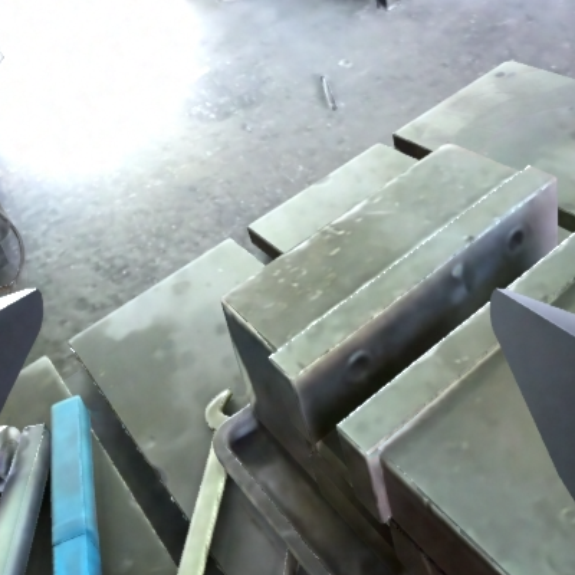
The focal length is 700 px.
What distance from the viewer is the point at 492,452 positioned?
0.240 metres

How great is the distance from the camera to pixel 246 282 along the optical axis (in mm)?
324

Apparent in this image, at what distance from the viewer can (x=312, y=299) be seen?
30.7 cm

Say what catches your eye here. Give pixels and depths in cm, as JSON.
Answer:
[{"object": "long blue bar", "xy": [81, 499], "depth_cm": 42.3}]

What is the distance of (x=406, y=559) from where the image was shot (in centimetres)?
28.7

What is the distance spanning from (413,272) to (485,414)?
0.075m

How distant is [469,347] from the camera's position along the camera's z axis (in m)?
0.269

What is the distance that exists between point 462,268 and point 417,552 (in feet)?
0.383

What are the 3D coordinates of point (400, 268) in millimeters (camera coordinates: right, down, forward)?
(49, -9, 307)

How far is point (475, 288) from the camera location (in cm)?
32.8

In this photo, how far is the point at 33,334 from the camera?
121 mm

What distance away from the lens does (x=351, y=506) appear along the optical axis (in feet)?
1.056

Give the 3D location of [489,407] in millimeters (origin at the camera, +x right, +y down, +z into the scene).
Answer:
(70, 40, 251)

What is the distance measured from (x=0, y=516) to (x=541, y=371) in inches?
15.84
